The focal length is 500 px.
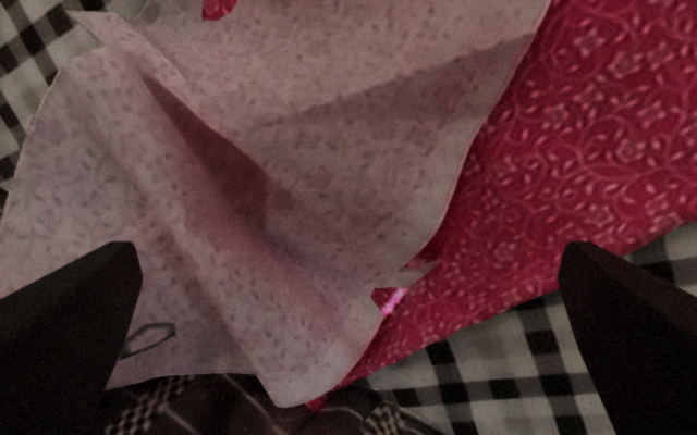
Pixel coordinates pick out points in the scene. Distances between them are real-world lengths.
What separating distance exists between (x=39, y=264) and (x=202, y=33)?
9.6 centimetres

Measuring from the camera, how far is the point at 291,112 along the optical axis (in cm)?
15.6

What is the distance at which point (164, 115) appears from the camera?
153 millimetres

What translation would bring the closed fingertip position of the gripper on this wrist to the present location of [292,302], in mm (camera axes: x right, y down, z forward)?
(-20, 21, 76)

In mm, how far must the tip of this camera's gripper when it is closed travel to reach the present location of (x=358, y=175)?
60

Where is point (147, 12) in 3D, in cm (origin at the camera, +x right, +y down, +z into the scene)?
(-7.4, -7.6, 18.6)

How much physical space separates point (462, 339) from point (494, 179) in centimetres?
7.5

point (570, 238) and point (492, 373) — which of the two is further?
point (492, 373)

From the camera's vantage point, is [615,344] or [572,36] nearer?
[615,344]

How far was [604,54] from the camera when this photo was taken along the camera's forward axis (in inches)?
5.63

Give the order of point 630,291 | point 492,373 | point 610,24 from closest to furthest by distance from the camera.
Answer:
point 630,291, point 610,24, point 492,373

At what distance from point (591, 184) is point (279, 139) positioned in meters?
0.10

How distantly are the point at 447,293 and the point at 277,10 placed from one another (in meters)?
0.12

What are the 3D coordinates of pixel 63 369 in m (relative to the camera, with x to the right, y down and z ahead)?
(-0.044, 0.024, 0.079)

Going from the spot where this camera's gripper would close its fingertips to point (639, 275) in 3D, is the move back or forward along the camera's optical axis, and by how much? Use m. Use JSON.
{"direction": "back", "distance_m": 0.019}

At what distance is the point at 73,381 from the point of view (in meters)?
0.08

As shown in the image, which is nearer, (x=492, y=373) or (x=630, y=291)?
(x=630, y=291)

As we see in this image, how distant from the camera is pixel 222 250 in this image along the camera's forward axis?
0.534 ft

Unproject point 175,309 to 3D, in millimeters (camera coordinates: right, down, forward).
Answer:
(-57, 30, 166)

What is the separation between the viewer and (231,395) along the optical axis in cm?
22.8

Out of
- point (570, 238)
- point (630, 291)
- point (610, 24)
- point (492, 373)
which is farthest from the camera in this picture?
point (492, 373)

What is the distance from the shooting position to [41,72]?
228mm

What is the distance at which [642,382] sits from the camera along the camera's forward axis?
78mm

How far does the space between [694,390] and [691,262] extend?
0.12 m

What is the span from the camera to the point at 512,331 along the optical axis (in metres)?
0.20

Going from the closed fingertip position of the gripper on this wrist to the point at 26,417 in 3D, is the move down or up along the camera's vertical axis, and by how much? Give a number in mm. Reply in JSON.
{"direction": "down", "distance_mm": 19}

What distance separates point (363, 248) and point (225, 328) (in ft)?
0.18
